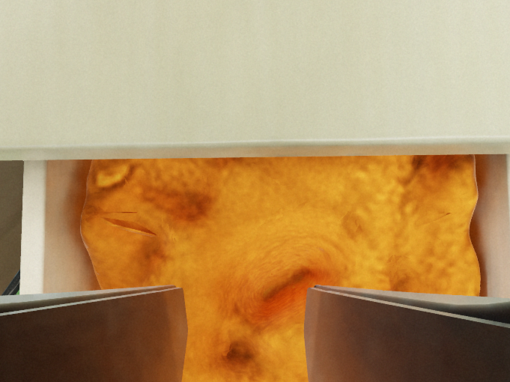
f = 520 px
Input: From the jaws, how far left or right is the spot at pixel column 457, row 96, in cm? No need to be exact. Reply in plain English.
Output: Close to 4 centimetres to the right.
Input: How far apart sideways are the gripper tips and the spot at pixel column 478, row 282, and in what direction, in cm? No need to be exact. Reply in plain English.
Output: 5 centimetres to the right, more or less.
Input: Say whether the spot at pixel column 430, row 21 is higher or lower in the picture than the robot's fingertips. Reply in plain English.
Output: The spot at pixel column 430, row 21 is higher in the picture.
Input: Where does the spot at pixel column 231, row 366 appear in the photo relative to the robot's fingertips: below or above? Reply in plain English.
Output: The spot at pixel column 231, row 366 appears below the robot's fingertips in the photo.
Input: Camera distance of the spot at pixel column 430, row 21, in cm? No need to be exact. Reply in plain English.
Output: Roughly 10 centimetres from the viewpoint.
